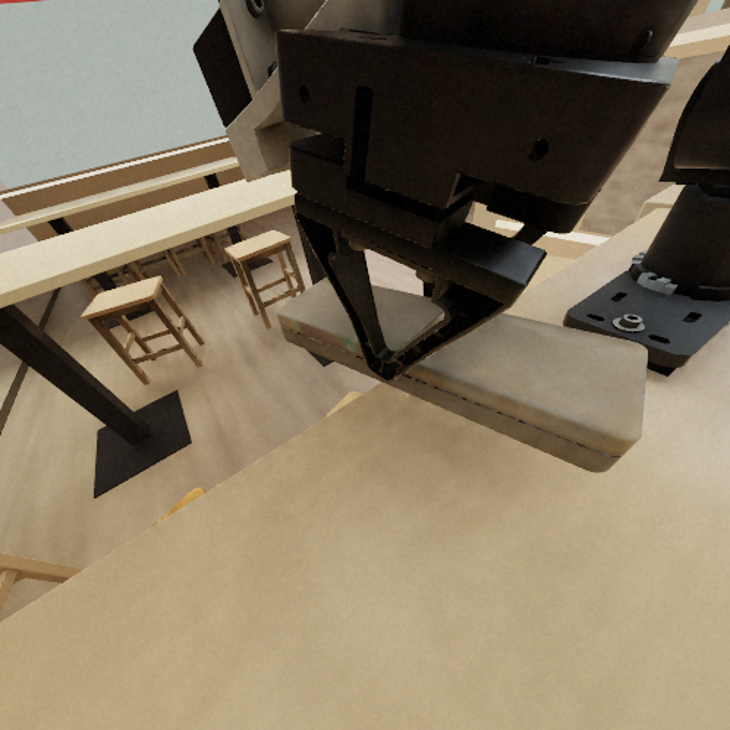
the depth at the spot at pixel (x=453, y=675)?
Around 11 centimeters.
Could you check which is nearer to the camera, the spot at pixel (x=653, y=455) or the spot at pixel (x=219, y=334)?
The spot at pixel (x=653, y=455), by the look of it.
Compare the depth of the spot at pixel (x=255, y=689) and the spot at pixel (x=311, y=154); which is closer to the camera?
It's the spot at pixel (x=311, y=154).
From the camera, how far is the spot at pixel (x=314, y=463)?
I'd say 17 centimeters.
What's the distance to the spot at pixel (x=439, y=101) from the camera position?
Estimated at 5 centimeters.
